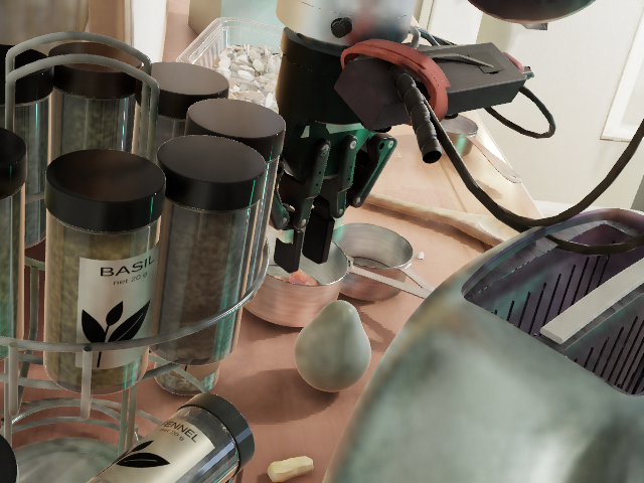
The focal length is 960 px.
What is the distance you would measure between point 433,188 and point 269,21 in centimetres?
38.1

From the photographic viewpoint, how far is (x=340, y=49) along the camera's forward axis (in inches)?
23.91

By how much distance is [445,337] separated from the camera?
0.403 meters

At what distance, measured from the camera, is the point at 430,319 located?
0.415m

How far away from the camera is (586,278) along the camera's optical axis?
547 mm

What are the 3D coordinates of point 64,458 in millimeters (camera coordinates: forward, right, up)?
(550, -147, -124)

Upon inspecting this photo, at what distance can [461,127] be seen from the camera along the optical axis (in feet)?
3.531

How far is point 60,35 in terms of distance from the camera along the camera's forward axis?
0.406 metres

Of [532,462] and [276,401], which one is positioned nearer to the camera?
[532,462]

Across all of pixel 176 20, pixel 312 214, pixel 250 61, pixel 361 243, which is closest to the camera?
pixel 312 214

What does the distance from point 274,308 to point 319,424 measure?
4.24 inches

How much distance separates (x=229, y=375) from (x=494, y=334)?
0.954 feet

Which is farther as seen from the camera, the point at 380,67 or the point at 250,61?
the point at 250,61

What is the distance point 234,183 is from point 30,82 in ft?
0.405

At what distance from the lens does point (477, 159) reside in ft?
3.433

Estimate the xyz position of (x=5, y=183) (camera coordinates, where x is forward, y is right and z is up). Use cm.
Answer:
(35.8, -11.8, 2.2)

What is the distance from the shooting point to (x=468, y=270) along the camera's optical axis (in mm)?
441
